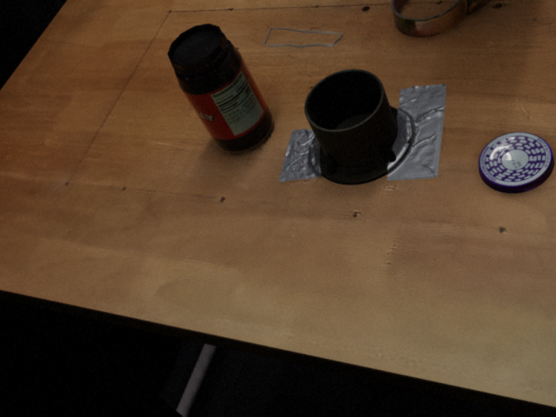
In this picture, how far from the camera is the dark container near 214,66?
Roughly 728 mm
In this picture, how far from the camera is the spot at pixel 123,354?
Roughly 1386 mm
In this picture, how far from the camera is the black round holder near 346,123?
Roughly 778 mm
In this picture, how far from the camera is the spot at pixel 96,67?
Roughly 1017 mm
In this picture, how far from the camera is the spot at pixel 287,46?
Roughly 898 mm
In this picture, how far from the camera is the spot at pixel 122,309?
Roughly 738 mm
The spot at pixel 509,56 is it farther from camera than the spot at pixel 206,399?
No
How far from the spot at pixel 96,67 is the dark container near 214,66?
Roughly 348 mm
